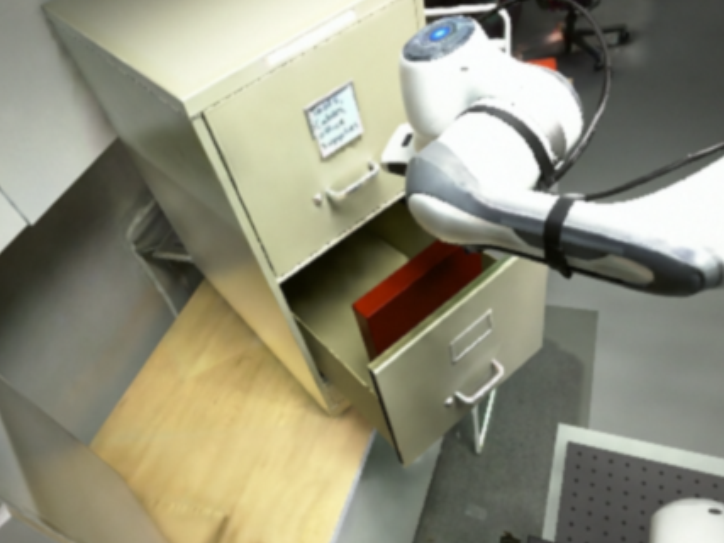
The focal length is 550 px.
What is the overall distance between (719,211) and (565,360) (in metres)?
1.93

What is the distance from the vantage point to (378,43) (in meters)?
0.77

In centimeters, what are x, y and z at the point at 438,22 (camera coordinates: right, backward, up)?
(7.1, -52.3, 23.4)

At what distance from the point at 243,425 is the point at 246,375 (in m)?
0.13

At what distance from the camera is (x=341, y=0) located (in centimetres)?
72.9

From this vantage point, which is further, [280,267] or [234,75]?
[280,267]

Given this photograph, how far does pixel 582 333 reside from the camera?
223.4 cm

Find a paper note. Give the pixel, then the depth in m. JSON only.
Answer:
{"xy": [339, 121], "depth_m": 0.788}

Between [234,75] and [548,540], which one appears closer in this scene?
[234,75]

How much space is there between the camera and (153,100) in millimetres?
746

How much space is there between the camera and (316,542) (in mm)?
1009

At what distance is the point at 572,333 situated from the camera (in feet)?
7.36

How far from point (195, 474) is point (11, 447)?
0.56m

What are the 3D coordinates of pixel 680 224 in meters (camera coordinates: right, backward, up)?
(0.205, -0.369, 0.030)

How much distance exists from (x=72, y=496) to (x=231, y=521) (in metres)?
0.43

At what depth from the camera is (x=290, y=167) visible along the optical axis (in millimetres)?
777

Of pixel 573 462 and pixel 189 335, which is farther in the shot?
pixel 189 335

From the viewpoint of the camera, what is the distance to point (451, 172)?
460 mm
